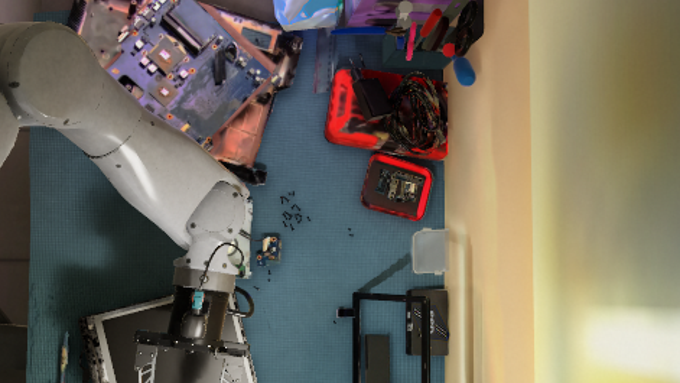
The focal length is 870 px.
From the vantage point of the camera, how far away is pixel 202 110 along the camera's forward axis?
1.251m

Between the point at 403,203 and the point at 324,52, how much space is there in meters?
0.256

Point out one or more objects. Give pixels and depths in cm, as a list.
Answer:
- black screen bezel [425,340]: 107.5 cm
- motherboard [195,77]: 125.4 cm
- small clear plastic box [425,257]: 128.0 cm
- laptop base shell [246,126]: 127.4 cm
- black power adapter [374,94]: 126.3 cm

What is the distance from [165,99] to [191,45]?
3.38 inches

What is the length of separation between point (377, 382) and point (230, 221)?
0.365 m

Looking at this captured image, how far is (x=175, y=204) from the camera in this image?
39.72 inches

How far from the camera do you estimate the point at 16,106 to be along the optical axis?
0.827 m

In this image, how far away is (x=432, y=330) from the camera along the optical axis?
4.183ft

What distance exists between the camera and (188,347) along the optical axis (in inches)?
41.78

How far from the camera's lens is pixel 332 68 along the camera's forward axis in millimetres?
1311

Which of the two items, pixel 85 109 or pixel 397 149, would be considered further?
pixel 397 149

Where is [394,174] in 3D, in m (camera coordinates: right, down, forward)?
(0.083, -0.026, 1.304)

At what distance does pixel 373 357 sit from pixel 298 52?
46.2cm

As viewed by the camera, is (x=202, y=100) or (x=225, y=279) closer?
(x=225, y=279)

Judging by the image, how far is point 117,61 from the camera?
123.7cm

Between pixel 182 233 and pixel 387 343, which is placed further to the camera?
pixel 387 343

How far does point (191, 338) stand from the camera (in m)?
1.048

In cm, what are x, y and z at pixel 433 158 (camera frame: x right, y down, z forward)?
(14.2, -5.0, 130.8)
